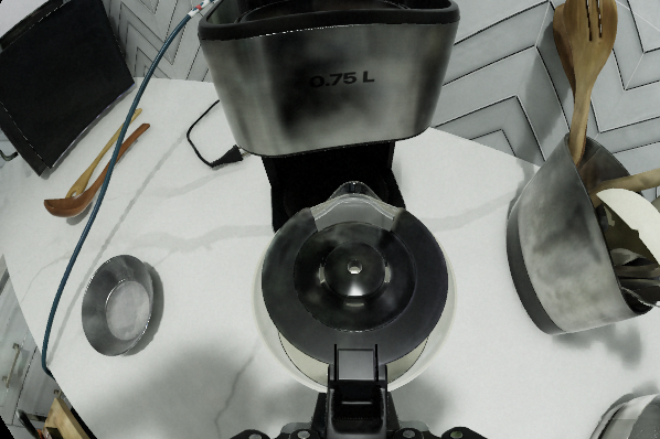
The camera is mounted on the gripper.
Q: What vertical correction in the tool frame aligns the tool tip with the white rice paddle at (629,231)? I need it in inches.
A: 3.6 in up
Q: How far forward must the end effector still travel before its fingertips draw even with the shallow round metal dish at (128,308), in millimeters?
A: ~132 mm
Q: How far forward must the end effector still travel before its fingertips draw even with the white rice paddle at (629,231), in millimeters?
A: ~38 mm
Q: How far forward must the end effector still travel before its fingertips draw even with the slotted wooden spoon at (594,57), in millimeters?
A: ~11 mm
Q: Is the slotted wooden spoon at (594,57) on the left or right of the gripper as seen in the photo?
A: right
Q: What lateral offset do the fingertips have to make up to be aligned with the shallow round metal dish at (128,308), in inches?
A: 11.0 in to the left
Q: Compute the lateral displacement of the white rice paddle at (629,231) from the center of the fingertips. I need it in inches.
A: 10.4 in to the right
